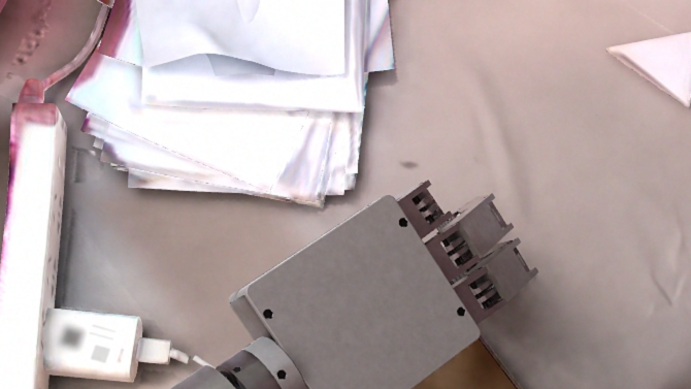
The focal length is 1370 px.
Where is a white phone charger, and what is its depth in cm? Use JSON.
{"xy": [98, 344], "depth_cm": 85.6}
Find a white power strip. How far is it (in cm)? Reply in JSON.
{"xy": [28, 202], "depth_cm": 86.3}
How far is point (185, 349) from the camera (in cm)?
88.4
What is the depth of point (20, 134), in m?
0.876
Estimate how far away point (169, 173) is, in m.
0.900
